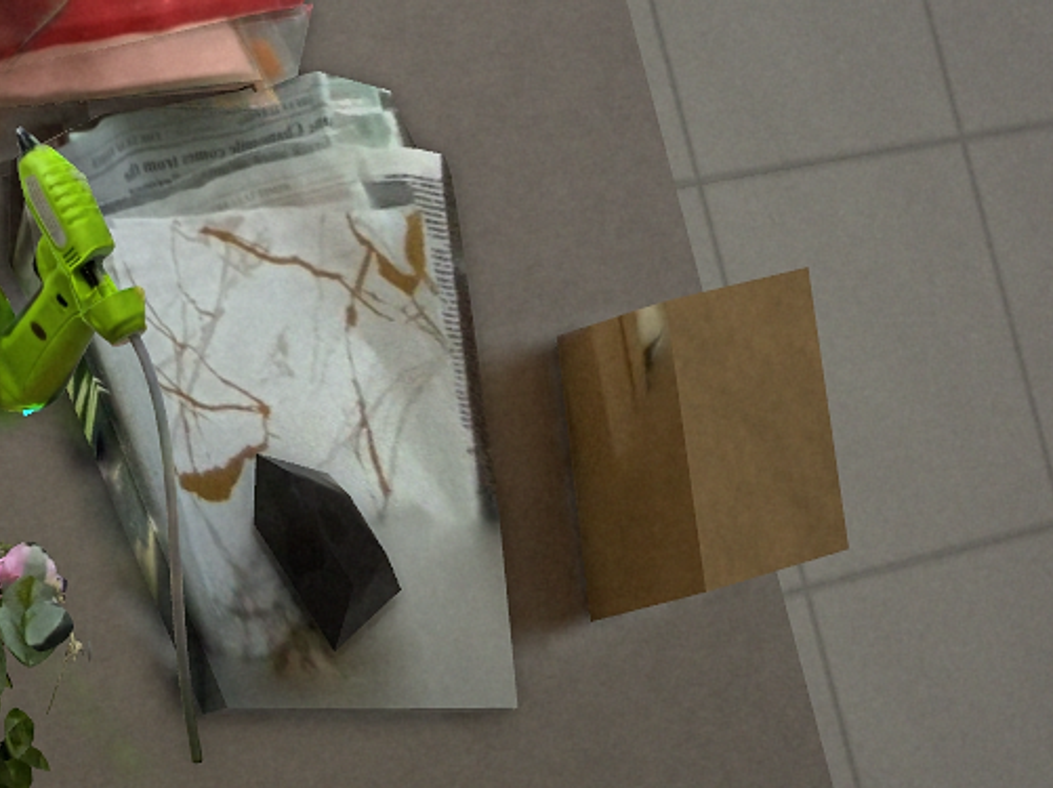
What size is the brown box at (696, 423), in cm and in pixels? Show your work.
Actual size ≈ 20.9 cm
Edge pixels: (678, 298), (720, 588)
Apparent size = √((720 − 678)² + (588 − 298)²) = 293 px
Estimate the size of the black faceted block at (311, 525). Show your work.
Actual size ≈ 13.3 cm
Edge pixels: (268, 456), (369, 617)
Apparent size = √((369 − 268)² + (617 − 456)²) = 190 px
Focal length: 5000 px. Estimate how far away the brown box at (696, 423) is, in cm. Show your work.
Depth = focal length × actual size ÷ apparent size = 5000 × 20.9 ÷ 293 = 356.7 cm
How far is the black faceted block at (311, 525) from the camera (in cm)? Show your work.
Depth = focal length × actual size ÷ apparent size = 5000 × 13.3 ÷ 190 = 350.0 cm
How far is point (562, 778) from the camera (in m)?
3.54
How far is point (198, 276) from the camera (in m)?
3.39
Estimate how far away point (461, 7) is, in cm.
362.8
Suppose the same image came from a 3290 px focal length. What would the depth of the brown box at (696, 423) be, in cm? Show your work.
Depth = focal length × actual size ÷ apparent size = 3290 × 20.9 ÷ 293 = 234.7 cm
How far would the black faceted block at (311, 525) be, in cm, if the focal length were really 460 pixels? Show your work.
Depth = focal length × actual size ÷ apparent size = 460 × 13.3 ÷ 190 = 32.2 cm
